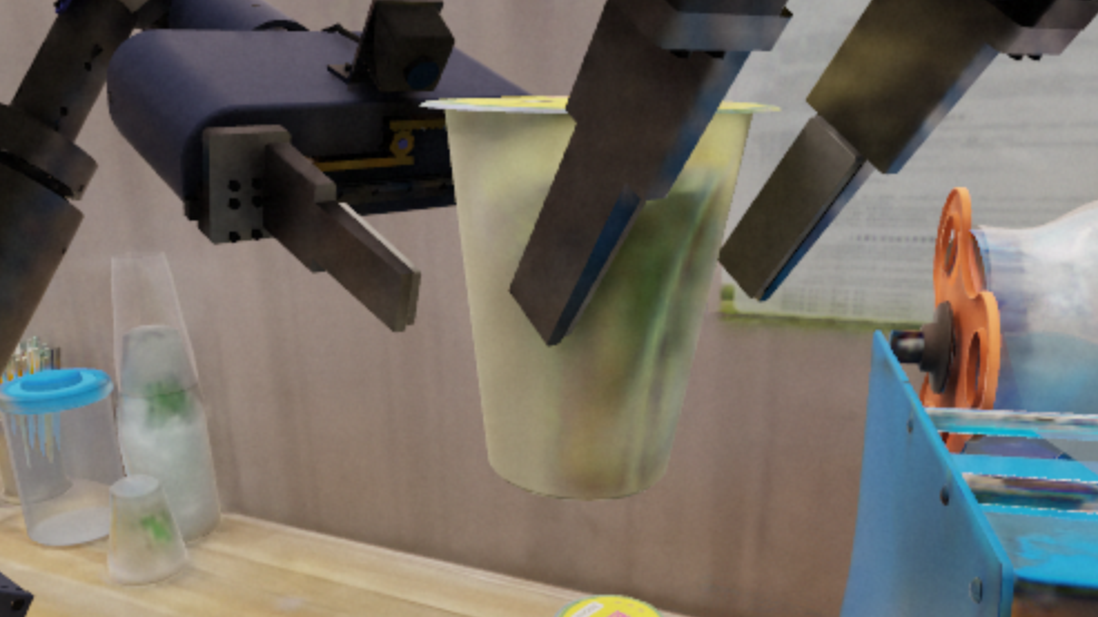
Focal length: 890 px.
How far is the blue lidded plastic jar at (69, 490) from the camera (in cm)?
115.8
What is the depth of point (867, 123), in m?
0.213
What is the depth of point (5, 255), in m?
0.407
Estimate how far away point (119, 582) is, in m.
1.022
